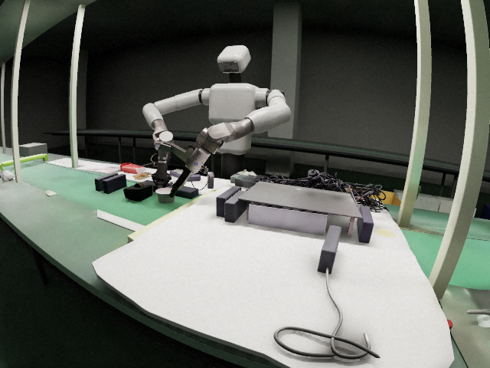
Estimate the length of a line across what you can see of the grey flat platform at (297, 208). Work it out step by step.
Physical size ≈ 33.1 cm
Opposite edges: (247, 202), (362, 217)
Apparent size = √((362 - 247)² + (217 - 202)²) = 116 px
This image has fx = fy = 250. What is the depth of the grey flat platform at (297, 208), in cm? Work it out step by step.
Distance from the camera = focal length · physical size / apparent size = 250 · 33.1 / 116 = 71.3 cm
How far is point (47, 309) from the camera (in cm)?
106.6
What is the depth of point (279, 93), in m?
1.165
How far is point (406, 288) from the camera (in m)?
0.427
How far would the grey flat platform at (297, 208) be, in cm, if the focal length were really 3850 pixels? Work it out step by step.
Distance from the camera = focal length · physical size / apparent size = 3850 · 33.1 / 116 = 1098.6 cm
